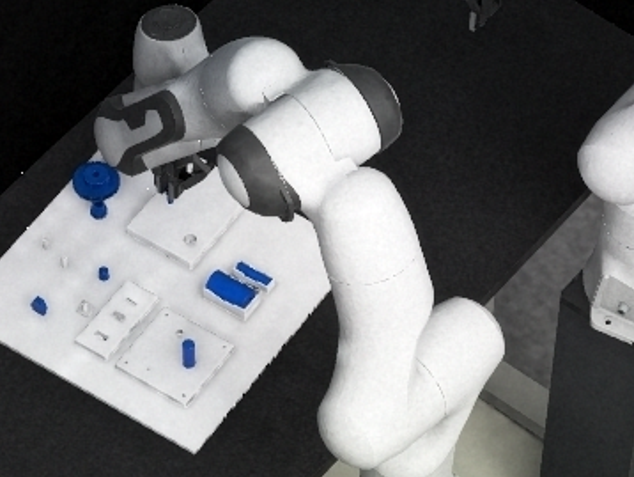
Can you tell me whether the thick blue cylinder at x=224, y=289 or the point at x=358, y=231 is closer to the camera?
the point at x=358, y=231
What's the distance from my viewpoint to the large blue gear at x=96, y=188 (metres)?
4.52 meters
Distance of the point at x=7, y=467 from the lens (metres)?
4.27 meters
